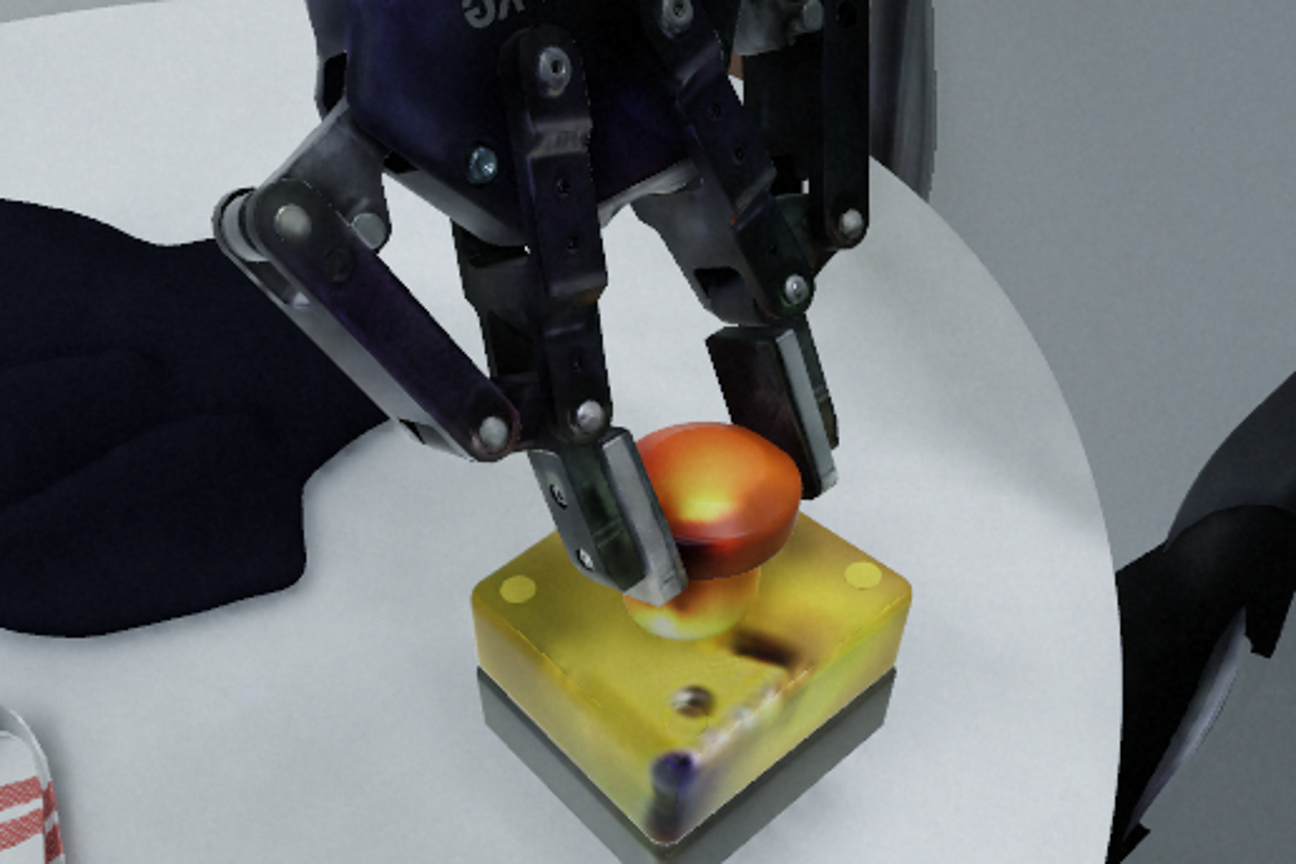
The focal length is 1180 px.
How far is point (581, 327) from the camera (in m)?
0.21
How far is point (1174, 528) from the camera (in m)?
0.39
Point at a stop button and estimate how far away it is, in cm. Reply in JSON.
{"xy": [762, 644], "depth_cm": 25.4}
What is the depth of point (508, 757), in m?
0.37
